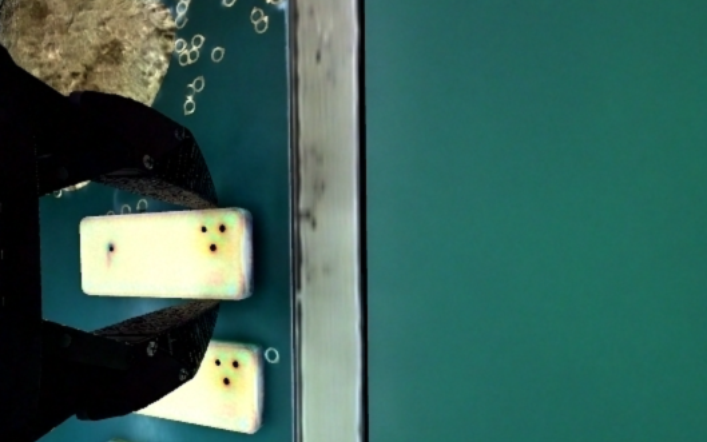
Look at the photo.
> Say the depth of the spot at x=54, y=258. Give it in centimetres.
about 24.1 centimetres
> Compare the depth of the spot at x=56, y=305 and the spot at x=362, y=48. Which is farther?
the spot at x=56, y=305
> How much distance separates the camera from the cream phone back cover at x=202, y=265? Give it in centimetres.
about 18.2 centimetres
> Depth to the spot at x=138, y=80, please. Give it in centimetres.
about 21.9 centimetres
